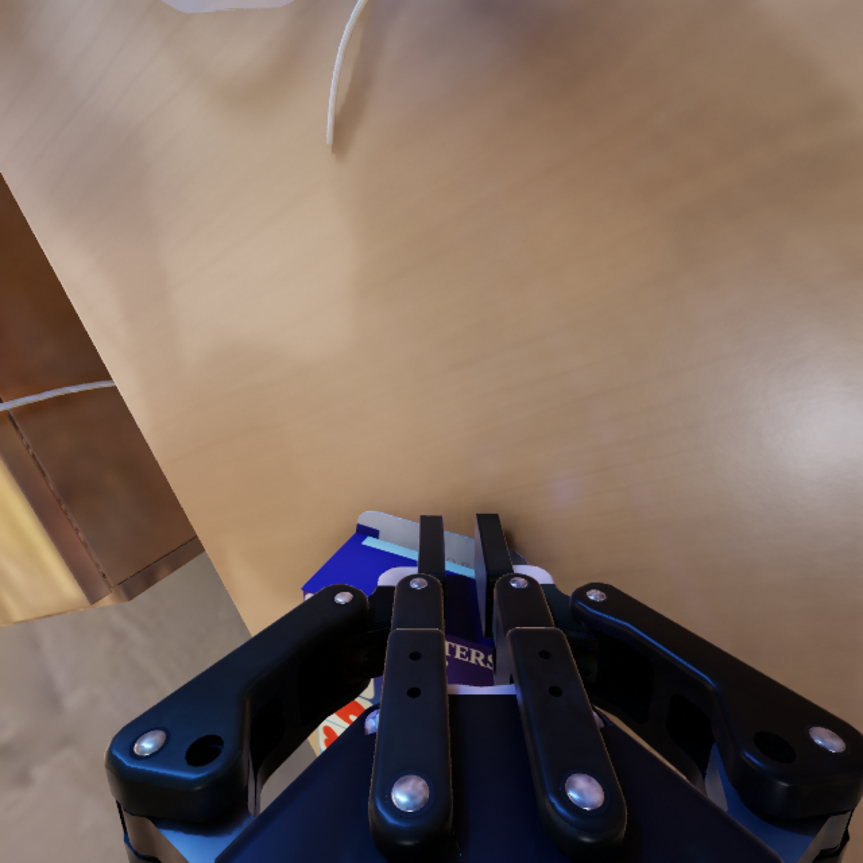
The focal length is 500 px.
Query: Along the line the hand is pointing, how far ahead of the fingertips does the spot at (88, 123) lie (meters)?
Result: 0.059 meters
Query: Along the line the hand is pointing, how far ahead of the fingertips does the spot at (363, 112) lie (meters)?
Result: 0.012 meters
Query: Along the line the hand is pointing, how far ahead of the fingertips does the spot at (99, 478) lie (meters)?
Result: 0.259 meters
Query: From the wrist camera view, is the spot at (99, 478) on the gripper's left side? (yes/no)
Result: yes
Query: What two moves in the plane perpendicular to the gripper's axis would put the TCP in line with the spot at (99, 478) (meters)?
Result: left 0.308 meters / down 0.084 meters
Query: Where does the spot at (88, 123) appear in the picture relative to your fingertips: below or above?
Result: above
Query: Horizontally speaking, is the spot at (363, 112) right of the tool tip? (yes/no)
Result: no
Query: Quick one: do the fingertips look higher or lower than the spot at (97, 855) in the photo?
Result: higher
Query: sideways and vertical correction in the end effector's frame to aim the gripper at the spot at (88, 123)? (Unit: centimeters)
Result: left 13.9 centimeters / up 14.4 centimeters
